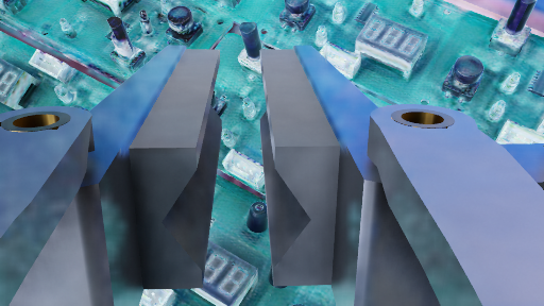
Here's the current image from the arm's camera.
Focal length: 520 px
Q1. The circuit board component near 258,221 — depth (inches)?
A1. Around 6.4in.

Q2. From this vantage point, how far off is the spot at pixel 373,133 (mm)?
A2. Around 49mm.

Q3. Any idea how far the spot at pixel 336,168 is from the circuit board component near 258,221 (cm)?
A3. Around 10.6cm.

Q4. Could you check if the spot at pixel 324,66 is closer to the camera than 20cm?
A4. Yes.

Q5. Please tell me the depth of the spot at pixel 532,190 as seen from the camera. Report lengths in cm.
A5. Around 3.5cm.

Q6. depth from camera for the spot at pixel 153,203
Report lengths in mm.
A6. Around 61mm.

